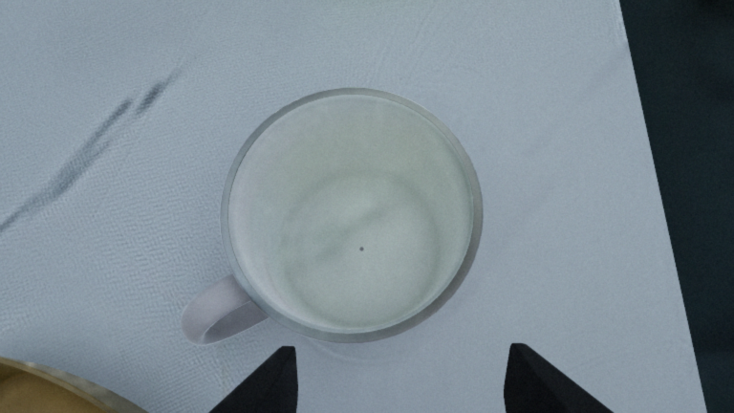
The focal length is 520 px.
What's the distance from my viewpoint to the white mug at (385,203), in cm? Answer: ~25.2cm
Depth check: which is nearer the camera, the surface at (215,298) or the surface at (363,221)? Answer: the surface at (215,298)
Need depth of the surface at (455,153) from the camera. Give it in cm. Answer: ~17.2cm
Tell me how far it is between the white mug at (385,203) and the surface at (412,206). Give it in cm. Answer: ~1.3cm
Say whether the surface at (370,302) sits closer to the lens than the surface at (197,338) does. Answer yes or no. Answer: no
